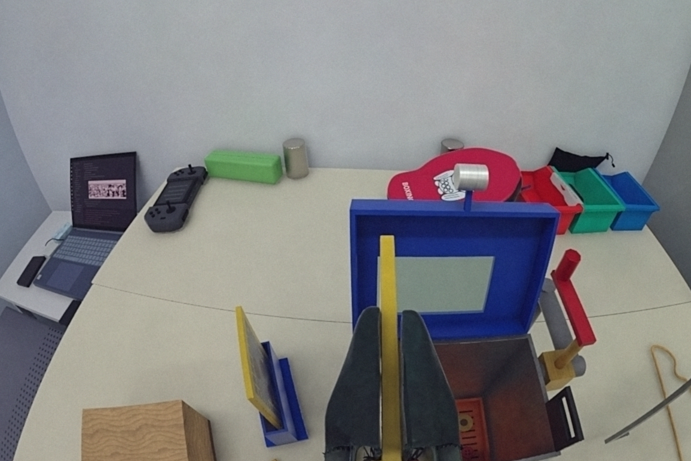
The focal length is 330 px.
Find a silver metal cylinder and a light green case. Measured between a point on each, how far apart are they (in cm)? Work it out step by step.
Silver metal cylinder: pixel (293, 156), depth ≈ 67.3 cm
Light green case: pixel (239, 163), depth ≈ 67.1 cm
Difference across the image ≈ 12.6 cm
Depth difference = 67.3 − 67.1 = 0.2 cm
Straight-line distance = √(difference across the image² + depth difference²) = √(12.6² + 0.2²) = 12.6 cm
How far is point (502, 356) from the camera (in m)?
0.256
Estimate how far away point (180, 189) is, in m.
0.629
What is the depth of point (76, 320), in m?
0.379
